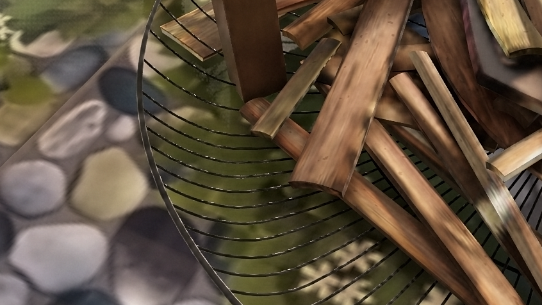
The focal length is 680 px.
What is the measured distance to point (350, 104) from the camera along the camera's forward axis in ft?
1.216

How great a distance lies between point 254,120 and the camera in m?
0.383

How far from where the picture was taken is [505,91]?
1.128 feet

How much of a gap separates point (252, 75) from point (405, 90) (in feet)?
0.286

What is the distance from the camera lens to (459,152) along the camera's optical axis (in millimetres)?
344

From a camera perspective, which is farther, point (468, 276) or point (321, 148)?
point (321, 148)

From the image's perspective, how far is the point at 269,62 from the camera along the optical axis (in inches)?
15.29

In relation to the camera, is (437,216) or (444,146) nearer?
(437,216)

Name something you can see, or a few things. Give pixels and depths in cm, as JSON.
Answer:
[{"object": "reddish-brown stick", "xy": [396, 231], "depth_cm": 32.6}, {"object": "dark slab", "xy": [508, 75], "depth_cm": 34.8}, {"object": "round black wire mesh", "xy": [175, 216], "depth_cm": 28.7}]

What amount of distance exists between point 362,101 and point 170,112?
10.5cm

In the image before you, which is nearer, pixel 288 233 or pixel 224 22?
pixel 288 233

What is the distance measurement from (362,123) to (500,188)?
79 mm

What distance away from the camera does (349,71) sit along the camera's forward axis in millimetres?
389

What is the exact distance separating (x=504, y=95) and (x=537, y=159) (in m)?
0.040

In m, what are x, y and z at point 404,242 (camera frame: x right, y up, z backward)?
(0.063, -0.043, -0.322)

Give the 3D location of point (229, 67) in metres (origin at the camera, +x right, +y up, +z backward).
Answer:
(-0.025, 0.051, -0.406)

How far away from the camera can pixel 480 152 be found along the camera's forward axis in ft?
1.113

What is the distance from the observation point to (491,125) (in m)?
0.350
